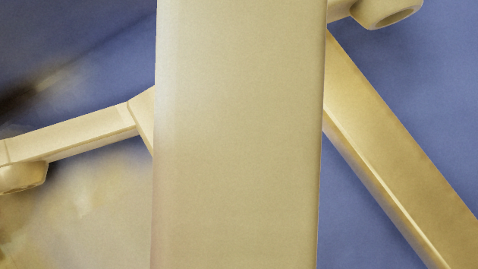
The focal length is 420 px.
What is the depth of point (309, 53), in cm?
7.6
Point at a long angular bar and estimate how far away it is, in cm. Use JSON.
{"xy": [385, 162], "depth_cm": 22.8}
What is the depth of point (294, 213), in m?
0.077
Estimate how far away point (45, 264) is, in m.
0.276
